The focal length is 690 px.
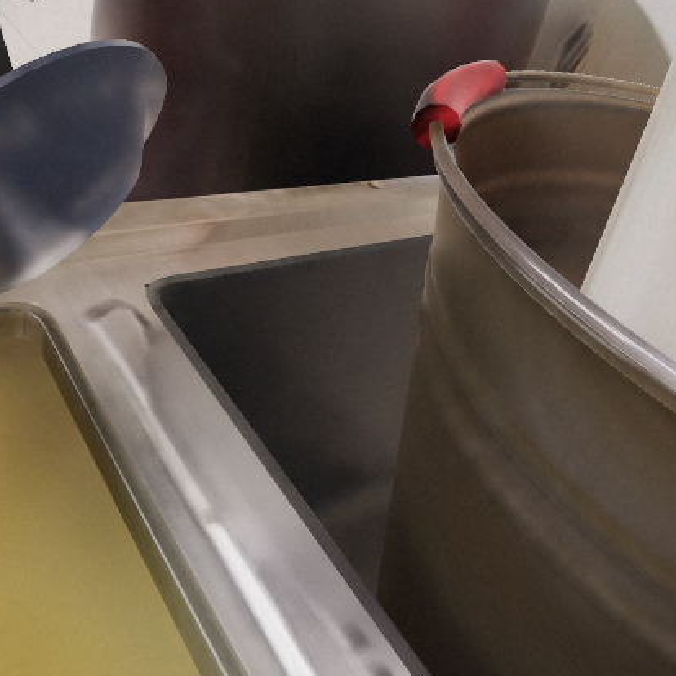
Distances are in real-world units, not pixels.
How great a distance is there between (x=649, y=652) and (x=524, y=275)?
0.108 metres

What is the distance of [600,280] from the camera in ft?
0.716

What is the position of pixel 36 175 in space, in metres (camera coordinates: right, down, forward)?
(-0.052, -0.028, 0.113)

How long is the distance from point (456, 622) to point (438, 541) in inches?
1.23

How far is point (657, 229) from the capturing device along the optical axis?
0.172 metres

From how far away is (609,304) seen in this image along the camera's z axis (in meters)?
0.201

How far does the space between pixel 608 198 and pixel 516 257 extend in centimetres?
24.9

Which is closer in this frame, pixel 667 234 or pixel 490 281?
pixel 667 234

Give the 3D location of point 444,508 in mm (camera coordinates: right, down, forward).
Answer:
(38, 61, 263)

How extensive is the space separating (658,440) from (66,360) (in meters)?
0.229

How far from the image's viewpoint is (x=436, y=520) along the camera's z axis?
0.271 meters

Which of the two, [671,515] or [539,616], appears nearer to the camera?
[671,515]

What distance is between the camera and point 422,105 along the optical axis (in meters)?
0.241

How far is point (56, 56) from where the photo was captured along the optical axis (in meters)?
0.105

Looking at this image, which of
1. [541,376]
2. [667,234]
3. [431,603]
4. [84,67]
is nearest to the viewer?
[84,67]

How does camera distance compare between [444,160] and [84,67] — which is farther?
[444,160]

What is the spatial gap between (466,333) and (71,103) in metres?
0.147

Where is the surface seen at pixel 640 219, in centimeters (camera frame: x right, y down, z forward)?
(7.8, -3.1, 18.7)

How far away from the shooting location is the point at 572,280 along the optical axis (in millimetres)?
413

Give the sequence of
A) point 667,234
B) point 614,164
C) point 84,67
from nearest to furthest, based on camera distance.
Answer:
1. point 84,67
2. point 667,234
3. point 614,164

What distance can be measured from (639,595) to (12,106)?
0.189 meters

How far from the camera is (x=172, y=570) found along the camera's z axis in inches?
9.21

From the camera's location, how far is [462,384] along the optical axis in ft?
0.758
